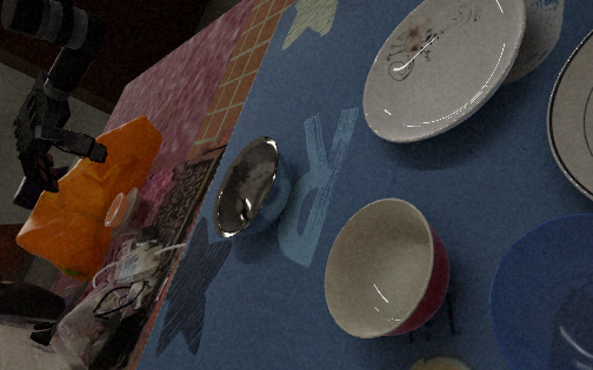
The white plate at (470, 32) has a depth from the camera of 39.6 cm.
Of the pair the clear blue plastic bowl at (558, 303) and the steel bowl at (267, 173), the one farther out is the steel bowl.
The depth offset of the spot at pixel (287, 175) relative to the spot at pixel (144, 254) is -53.5 cm.
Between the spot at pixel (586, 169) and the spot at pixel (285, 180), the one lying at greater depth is the spot at pixel (285, 180).
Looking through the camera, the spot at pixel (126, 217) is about 123.5 cm away.
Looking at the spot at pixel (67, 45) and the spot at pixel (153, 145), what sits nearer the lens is the spot at pixel (67, 45).
